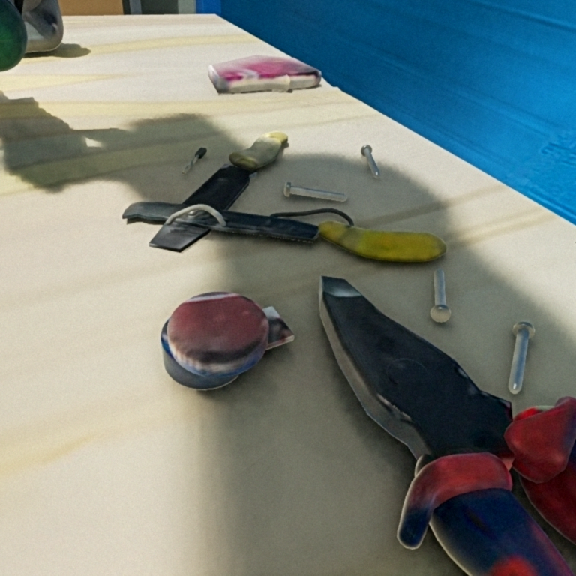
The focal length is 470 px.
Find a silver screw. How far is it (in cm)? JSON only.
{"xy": [520, 329], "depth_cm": 16.9}
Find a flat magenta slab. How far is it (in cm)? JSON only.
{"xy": [236, 77], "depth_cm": 34.5}
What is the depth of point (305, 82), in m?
0.369
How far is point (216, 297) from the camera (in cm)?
14.7
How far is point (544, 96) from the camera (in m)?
0.743
